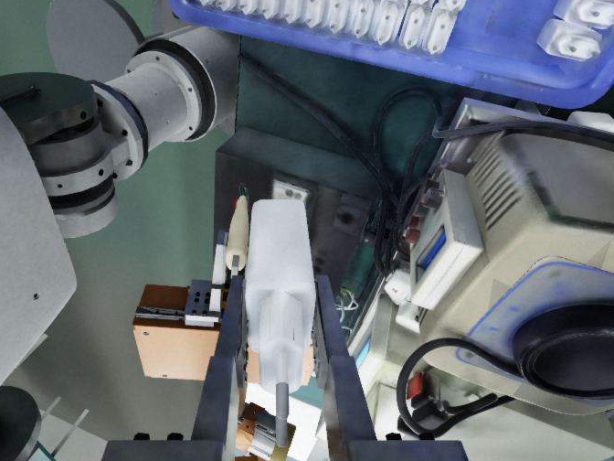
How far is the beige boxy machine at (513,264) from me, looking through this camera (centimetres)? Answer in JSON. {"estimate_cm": 27.2}
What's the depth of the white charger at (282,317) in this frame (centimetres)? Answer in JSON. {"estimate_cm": 10.7}
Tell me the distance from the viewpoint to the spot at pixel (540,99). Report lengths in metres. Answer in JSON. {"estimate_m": 0.401}
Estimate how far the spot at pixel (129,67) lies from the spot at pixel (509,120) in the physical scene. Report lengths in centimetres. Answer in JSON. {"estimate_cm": 51.5}
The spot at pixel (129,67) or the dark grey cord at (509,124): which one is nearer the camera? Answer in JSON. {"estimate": "dark grey cord at (509,124)"}
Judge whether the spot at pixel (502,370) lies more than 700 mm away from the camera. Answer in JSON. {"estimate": false}
